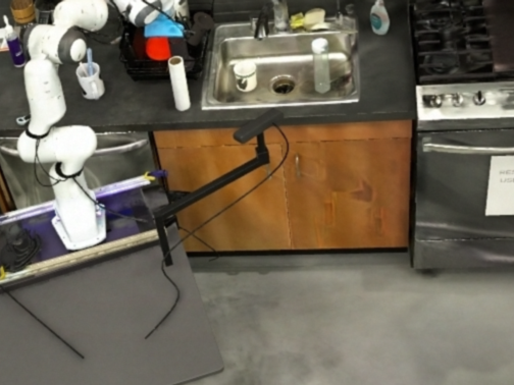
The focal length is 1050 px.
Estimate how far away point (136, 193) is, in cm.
365.6
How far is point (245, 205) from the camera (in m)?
4.059
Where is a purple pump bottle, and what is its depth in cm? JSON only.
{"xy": [16, 55], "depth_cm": 404.1}
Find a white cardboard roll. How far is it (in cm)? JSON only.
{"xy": [181, 74], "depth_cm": 365.1}
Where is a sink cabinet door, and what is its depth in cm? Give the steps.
Position in the image: (372, 179)
Endpoints: (286, 195), (409, 192)
Span in the image = sqrt((409 - 286)**2 + (195 - 192)**2) = 123 px
Physical span ~ 45.3 cm
Depth = focal length * physical span / span in the image = 1050 * 45.3 / 123 = 386.7 cm
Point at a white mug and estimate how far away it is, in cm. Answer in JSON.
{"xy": [87, 84], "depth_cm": 383.3}
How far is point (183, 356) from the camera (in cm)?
321.6
